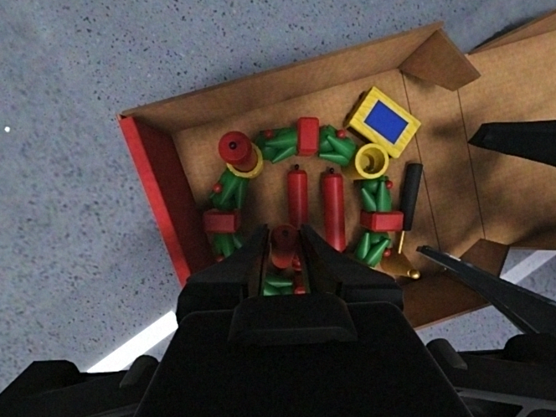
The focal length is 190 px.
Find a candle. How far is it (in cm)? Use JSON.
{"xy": [286, 244], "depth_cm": 9.9}
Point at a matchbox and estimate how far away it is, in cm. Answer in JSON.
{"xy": [383, 119], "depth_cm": 14.2}
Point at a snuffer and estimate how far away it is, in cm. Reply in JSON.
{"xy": [412, 185], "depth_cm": 15.2}
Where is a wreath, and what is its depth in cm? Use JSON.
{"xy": [223, 194], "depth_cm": 13.0}
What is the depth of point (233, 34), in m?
0.146
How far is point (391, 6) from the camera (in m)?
0.151
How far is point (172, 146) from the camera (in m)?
0.143
